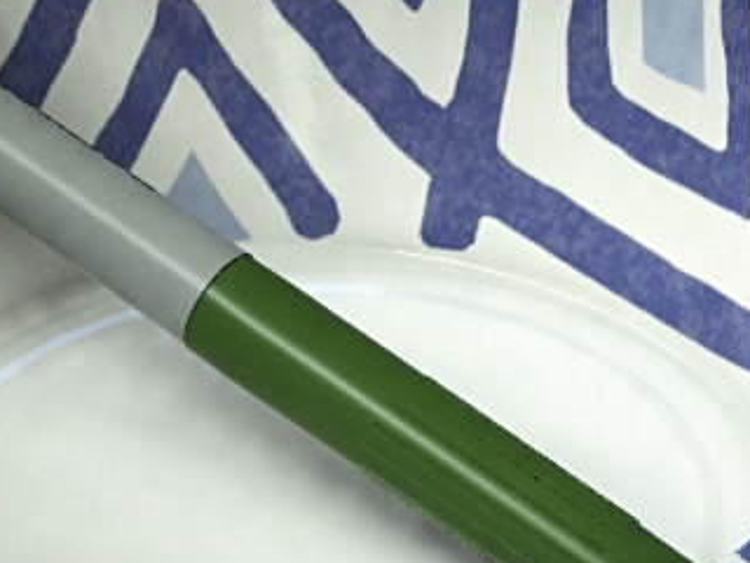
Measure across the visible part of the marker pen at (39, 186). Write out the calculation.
Actual size ≈ 1.1 cm
Edge pixels: (15, 222), (74, 136)
Size in the image = √((74 − 15)² + (222 − 136)²) = 104 px
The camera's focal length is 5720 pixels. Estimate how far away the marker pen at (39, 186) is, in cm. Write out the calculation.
Distance from the camera = focal length × actual size / size in the image = 5720 × 1.1 / 104 = 60.5 cm
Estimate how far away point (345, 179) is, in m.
0.63
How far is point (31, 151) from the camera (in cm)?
58.5
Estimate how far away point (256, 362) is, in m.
0.58
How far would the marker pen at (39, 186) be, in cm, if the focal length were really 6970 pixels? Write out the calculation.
Distance from the camera = focal length × actual size / size in the image = 6970 × 1.1 / 104 = 73.7 cm
